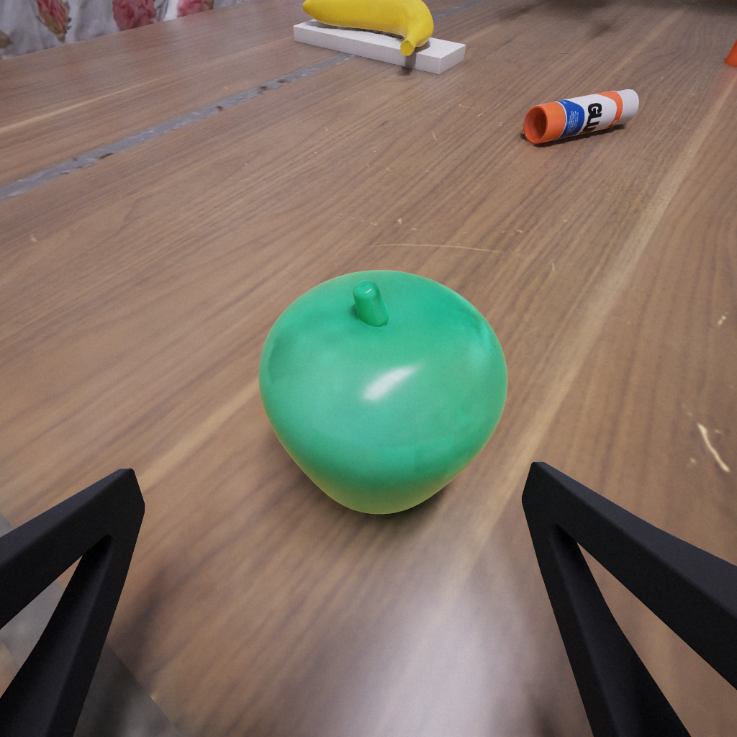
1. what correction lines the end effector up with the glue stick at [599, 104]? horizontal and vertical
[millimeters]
Right 205 mm / up 88 mm.
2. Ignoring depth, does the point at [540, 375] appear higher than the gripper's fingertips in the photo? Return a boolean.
True.
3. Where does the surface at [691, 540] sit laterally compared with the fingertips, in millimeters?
Right 118 mm.
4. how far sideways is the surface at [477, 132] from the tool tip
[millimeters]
Right 116 mm.
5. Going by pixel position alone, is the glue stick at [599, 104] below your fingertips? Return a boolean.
False.
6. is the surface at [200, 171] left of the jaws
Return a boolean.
True
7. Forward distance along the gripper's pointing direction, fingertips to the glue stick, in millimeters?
302 mm.
